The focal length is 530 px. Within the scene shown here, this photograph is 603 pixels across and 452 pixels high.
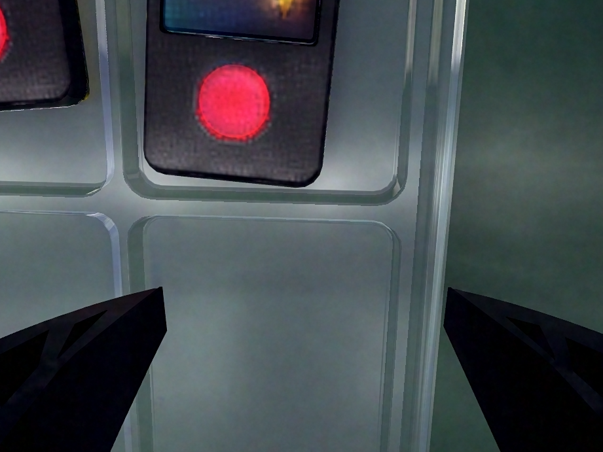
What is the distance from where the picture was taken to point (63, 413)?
7.7 centimetres

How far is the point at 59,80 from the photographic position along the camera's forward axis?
15.4 cm

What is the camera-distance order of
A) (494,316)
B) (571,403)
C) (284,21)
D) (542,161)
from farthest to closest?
(542,161)
(284,21)
(494,316)
(571,403)

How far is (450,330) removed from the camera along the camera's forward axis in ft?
0.387

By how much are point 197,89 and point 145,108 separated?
17 millimetres

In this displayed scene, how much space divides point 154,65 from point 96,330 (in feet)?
0.289

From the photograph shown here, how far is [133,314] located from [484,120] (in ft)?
0.397

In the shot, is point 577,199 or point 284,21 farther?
point 577,199

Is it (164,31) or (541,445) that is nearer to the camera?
(541,445)

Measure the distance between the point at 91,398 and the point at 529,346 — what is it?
0.072m

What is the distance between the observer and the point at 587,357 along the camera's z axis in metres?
0.086

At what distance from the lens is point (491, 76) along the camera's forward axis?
16.3cm

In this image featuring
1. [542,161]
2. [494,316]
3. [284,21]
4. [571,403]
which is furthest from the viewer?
[542,161]

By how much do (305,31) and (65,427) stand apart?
115 millimetres

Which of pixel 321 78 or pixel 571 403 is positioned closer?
pixel 571 403

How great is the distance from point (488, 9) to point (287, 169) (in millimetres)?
77

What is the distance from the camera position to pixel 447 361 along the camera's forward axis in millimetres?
184

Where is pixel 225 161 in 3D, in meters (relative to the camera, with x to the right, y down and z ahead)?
(-0.023, -0.019, 0.157)

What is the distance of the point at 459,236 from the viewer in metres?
0.174

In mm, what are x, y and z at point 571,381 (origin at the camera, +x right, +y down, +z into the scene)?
(39, 22, 76)

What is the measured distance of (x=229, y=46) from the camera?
0.490 ft

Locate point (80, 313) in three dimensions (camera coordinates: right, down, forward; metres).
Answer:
(-0.043, 0.017, 0.101)

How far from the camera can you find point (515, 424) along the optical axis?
89 millimetres
